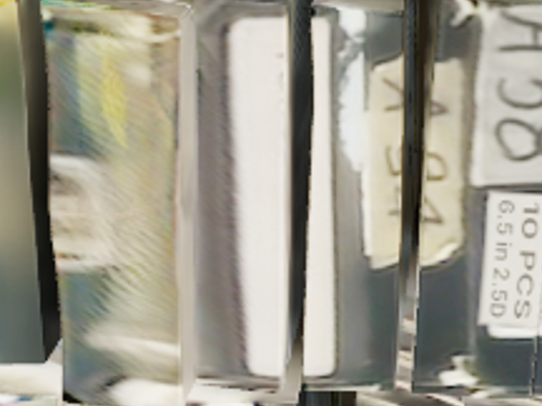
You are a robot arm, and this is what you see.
(1) What depth would a depth sensor at the camera report for the surface at (232,342)?
Solution: 36.7 centimetres
(2) What depth would a depth sensor at the camera report for the surface at (294,271)?
Solution: 39.1 centimetres
(3) What depth would a depth sensor at the camera report for the surface at (478,216)?
Solution: 34.8 centimetres
